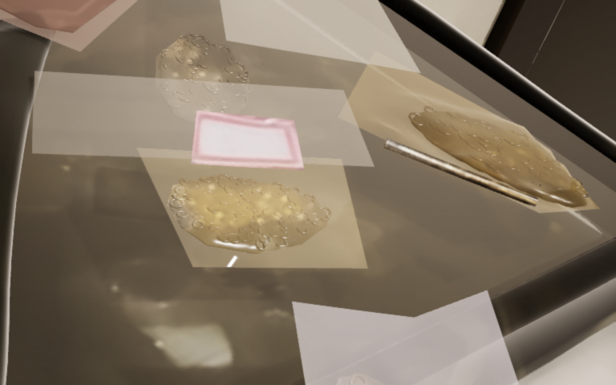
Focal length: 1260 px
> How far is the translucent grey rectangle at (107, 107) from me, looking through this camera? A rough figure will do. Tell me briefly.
31 cm.
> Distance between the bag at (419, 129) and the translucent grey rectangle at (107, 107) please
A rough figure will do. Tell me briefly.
About 11 cm, straight-line.
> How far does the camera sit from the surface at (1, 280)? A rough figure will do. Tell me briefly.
The surface at (1, 280) sits about 23 cm away.
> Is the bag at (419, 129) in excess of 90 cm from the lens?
no
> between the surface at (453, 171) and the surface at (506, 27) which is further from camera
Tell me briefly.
Looks like the surface at (506, 27).
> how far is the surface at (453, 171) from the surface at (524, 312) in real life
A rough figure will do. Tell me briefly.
Roughly 6 cm.
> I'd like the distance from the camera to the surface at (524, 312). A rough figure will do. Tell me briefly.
Roughly 31 cm.
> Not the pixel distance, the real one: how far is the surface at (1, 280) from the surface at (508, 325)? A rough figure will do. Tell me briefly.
About 13 cm, straight-line.
